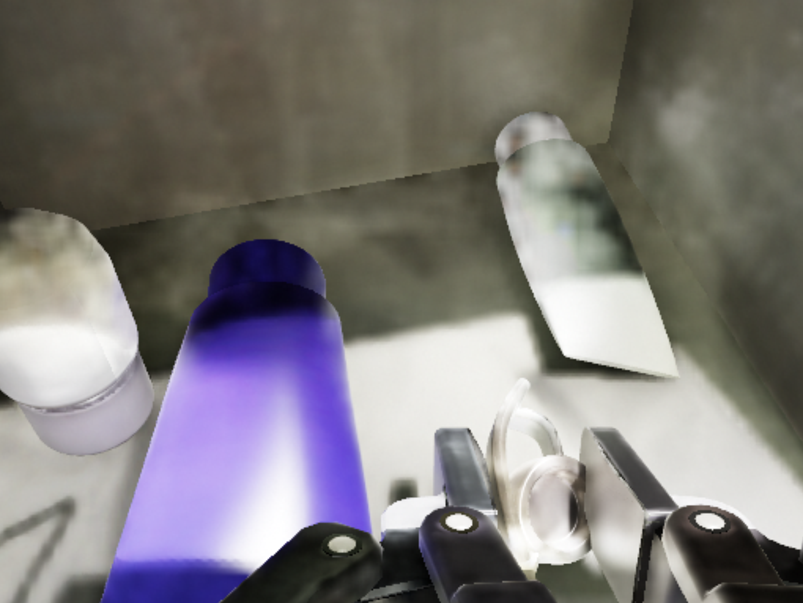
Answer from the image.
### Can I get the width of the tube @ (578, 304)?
36 millimetres.

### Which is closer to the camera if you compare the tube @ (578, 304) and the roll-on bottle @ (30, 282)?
The roll-on bottle.

